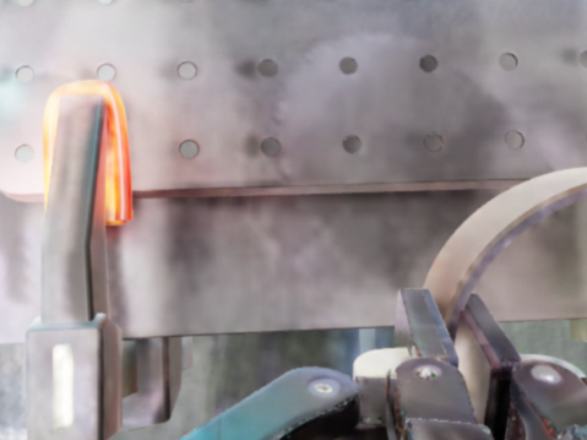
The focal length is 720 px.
I want the depth gap: how far behind the tape roll @ 463,251 is the spot at pixel 210,60 in cm? Number only.

6.9

camera to the spot at pixel 488,284 distance pls
Measure in cm. Number only.

23.4

Taking depth into account, what's the distance between the spot at pixel 488,284 and the tape roll @ 463,251 in cm? Number only.

7.8

camera to the spot at pixel 88,179 distance pls
Measure in cm. Number only.

20.2

